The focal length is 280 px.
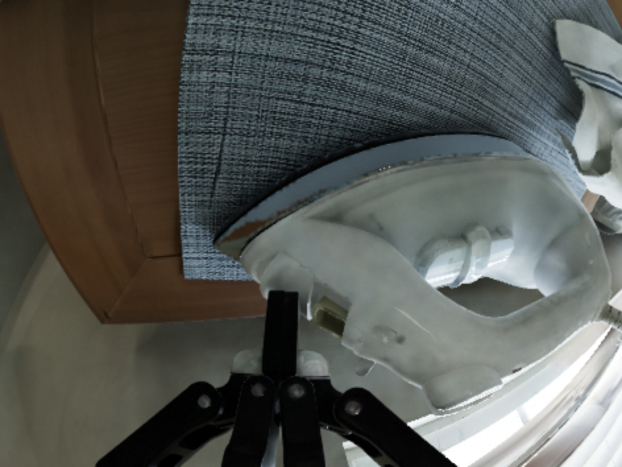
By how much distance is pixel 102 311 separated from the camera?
18.9 centimetres

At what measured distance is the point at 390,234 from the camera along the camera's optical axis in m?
0.131

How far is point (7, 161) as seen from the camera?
25.2 centimetres

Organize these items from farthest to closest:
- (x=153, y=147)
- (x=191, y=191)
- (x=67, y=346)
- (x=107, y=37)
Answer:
(x=67, y=346) → (x=191, y=191) → (x=153, y=147) → (x=107, y=37)

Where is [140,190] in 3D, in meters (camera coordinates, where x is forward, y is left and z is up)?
(0.138, 0.097, 0.025)

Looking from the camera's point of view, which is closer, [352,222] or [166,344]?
[352,222]

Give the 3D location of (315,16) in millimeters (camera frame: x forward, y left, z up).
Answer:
(101, -2, 99)

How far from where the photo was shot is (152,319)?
0.680ft

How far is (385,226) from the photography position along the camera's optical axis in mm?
129

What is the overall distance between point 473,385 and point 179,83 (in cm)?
17.5

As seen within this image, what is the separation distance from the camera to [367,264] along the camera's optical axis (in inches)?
4.54

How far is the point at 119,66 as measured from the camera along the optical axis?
94 millimetres

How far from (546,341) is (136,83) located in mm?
224

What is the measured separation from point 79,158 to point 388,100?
173 millimetres

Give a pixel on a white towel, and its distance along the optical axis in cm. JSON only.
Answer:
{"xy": [606, 144], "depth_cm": 13.7}

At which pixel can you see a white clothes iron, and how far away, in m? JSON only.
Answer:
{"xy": [332, 239], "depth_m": 0.125}

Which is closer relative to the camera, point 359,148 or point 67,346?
point 359,148

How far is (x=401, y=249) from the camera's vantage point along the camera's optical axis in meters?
0.135

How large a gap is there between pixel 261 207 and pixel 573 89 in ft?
0.914
